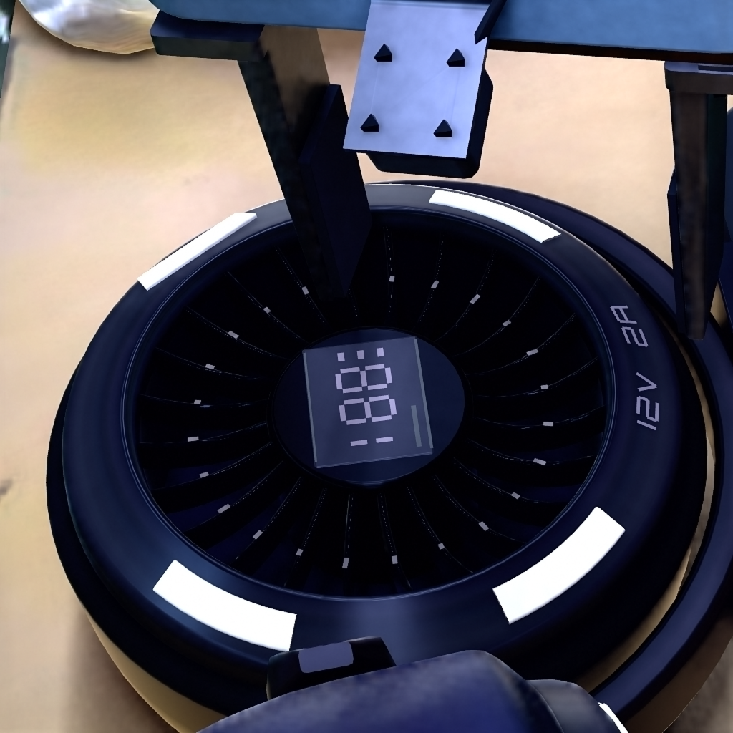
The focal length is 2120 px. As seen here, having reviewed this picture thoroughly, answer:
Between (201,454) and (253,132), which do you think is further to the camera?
(253,132)

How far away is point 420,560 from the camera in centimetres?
59.1

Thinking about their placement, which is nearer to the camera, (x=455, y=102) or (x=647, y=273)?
(x=455, y=102)

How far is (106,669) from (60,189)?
8.02 inches

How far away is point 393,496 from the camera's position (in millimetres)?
564

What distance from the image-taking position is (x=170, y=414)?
59.0 cm

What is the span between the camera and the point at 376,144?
1.462 ft

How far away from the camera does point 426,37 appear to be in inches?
17.69

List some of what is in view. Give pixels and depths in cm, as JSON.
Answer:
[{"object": "white strip", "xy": [555, 582], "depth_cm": 53.5}]

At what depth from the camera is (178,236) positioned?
0.748 m

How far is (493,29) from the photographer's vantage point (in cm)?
45.8

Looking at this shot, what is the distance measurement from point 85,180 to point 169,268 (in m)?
0.171

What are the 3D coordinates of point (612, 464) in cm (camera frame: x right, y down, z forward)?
(6.4, 2.6, 55.3)

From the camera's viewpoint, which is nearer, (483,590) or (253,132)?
(483,590)

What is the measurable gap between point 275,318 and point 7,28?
0.912 feet

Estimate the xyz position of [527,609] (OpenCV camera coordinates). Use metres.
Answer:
(0.041, 0.061, 0.531)

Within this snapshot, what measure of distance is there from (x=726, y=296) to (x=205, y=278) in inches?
5.83

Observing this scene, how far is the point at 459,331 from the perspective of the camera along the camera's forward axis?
1.971 feet
